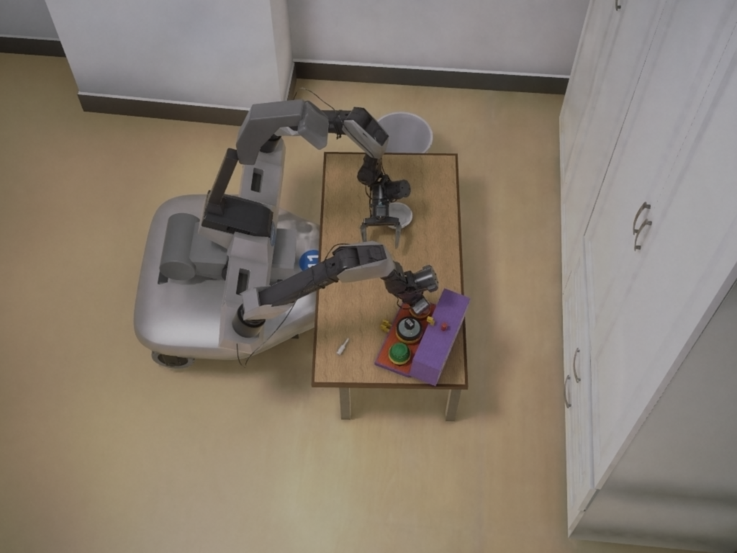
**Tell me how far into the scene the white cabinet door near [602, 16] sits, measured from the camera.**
approx. 2.7m

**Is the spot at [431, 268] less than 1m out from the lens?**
no

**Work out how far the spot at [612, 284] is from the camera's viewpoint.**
approx. 2.4m

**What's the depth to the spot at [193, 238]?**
approx. 2.8m

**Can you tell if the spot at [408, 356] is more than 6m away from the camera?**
no

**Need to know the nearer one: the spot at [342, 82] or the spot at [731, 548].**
the spot at [731, 548]

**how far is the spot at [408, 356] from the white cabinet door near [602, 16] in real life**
approx. 1.2m

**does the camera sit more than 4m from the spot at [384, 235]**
no

